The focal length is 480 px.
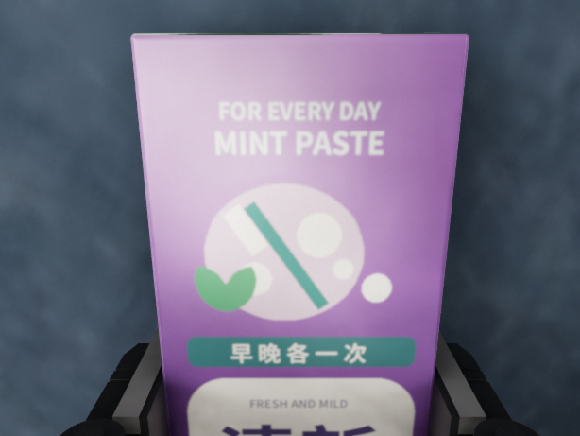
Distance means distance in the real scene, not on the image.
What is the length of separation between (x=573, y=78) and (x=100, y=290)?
14.4 centimetres

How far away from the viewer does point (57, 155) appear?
0.131 meters

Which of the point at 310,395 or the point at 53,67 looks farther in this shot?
the point at 53,67

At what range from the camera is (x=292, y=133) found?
0.085 meters

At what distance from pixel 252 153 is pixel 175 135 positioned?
0.014 m

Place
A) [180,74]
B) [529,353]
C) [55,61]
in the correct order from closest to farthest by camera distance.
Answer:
[180,74] → [55,61] → [529,353]

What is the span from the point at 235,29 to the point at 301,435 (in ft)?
0.320

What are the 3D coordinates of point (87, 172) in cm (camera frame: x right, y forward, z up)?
(-5.6, 13.2, 1.2)

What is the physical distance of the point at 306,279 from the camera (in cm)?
9.3

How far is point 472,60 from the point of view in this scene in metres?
0.123

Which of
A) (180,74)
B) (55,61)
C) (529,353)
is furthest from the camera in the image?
(529,353)

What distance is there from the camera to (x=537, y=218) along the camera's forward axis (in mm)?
137

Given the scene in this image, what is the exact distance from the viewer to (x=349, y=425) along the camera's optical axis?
0.340 ft

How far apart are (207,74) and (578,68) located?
0.099 meters

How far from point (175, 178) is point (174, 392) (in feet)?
0.151

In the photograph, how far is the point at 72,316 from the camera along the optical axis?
14.6cm

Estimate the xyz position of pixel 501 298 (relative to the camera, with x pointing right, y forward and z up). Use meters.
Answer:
(0.064, 0.144, -0.024)

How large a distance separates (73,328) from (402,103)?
12.0 centimetres

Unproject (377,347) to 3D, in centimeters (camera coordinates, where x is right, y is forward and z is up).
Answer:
(1.8, 9.8, -2.6)

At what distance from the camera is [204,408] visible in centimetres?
10.2

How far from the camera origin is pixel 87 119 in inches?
5.03

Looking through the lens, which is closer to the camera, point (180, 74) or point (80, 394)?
point (180, 74)

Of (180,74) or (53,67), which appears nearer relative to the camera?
(180,74)
